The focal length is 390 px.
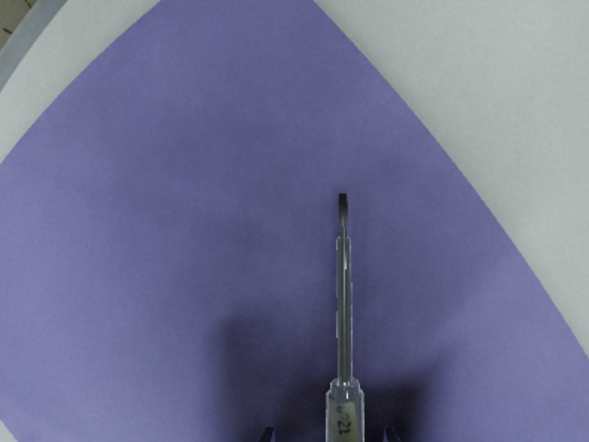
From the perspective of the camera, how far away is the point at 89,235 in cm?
14.0

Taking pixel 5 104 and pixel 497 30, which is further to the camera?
pixel 5 104

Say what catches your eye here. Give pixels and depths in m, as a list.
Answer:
- clear screwdriver (348,415): 0.123 m

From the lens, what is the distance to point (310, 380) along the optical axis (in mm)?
137

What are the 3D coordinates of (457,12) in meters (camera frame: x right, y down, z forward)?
(0.061, -0.078, 0.122)

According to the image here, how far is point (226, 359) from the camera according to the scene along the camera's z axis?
5.46 inches

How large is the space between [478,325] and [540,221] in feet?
0.15

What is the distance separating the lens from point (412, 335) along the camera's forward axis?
132mm

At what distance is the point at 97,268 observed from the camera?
0.462ft

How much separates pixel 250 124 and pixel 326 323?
0.243 feet

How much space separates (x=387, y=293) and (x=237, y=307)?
0.05m

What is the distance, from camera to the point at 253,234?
134mm

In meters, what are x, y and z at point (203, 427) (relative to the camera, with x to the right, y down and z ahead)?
(-0.038, 0.086, 0.143)

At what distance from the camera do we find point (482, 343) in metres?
0.13

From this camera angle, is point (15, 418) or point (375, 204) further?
point (15, 418)

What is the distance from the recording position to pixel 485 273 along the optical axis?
0.13 metres

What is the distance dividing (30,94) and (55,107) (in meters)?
0.02

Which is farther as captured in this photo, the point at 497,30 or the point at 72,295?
the point at 72,295
